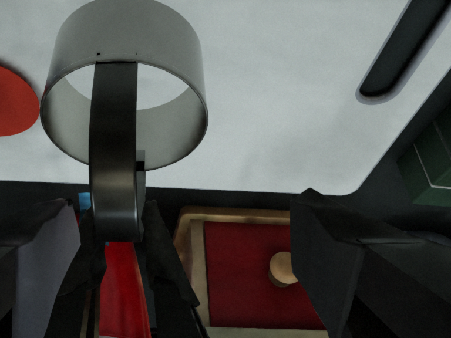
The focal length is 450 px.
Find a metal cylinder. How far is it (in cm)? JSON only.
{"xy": [100, 132], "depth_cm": 11.9}
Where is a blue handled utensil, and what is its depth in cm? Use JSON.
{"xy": [11, 101], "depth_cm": 25.2}
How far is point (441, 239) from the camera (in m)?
0.386
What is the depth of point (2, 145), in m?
0.290
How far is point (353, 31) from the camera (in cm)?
22.3
